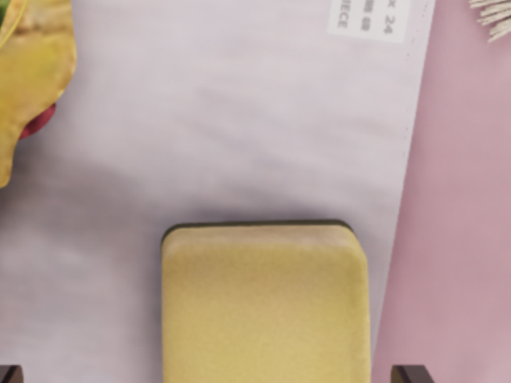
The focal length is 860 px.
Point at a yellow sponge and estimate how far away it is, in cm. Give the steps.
Position in the image: (265, 315)
Edge pixels: (163, 347), (369, 344)
Span in pixels = √((369 - 163)² + (347 - 344)²) = 206 px
Actual span ≈ 7.0 cm
Distance from the camera = focal length · actual span / span in pixels = 860 · 7.0 / 206 = 29.2 cm
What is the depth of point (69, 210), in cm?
31.5
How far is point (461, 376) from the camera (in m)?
0.331
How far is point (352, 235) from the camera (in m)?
0.299
